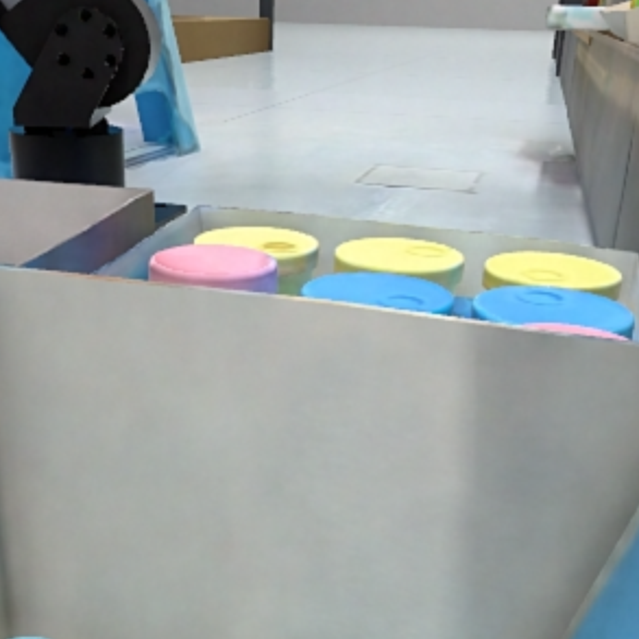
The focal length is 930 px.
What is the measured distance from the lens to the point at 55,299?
0.152 meters

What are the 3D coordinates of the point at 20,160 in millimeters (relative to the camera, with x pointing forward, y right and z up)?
(507, -161, 85)

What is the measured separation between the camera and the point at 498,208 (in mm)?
723

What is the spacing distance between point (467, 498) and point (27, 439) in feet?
0.253

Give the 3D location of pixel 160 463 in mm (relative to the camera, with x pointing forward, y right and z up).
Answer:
(156, -27, -25)

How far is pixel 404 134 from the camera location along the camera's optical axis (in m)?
1.130

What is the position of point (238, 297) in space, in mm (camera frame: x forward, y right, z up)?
(144, -13, 3)

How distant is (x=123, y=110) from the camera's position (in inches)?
50.51

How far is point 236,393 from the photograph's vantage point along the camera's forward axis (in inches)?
5.84

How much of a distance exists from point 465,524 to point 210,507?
0.141 feet

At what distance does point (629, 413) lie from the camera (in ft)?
0.430

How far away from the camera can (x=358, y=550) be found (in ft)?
0.492

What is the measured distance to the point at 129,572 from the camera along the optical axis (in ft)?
0.536

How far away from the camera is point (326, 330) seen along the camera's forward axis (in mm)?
142
